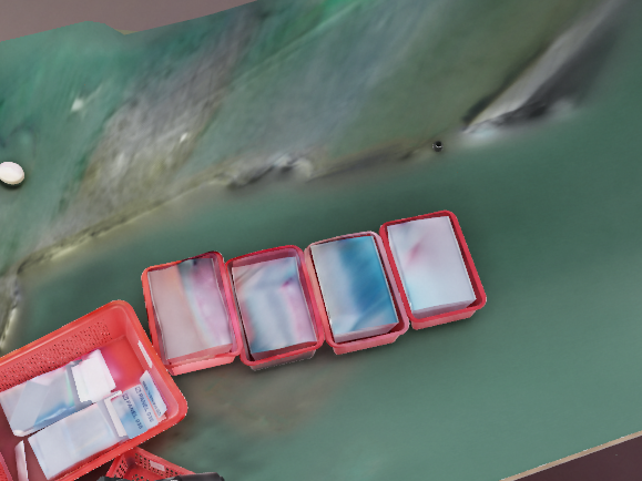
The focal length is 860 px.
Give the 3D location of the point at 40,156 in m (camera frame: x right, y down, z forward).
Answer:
(-0.583, -0.174, 1.764)

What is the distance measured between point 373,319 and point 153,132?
2.071ft

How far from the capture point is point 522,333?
165.2 centimetres

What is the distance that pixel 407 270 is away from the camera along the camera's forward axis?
5.291ft

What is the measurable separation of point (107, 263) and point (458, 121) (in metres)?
0.800

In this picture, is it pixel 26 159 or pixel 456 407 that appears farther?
pixel 26 159

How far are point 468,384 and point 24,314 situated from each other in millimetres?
845

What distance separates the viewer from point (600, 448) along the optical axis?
1.565 meters

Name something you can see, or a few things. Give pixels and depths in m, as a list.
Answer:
- whitish rectangular packet (63, 443): 1.475 m

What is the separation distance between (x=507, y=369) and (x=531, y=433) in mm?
124

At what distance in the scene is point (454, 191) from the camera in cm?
178.1

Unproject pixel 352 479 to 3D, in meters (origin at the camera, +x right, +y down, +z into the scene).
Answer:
(0.054, 0.420, 1.513)

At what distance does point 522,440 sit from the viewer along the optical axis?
5.120ft

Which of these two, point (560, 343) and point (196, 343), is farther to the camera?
point (560, 343)

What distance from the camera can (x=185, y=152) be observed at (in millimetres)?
1788

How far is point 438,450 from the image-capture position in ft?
5.065

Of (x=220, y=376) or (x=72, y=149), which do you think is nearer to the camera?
(x=220, y=376)

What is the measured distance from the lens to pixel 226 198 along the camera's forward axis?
1.745m
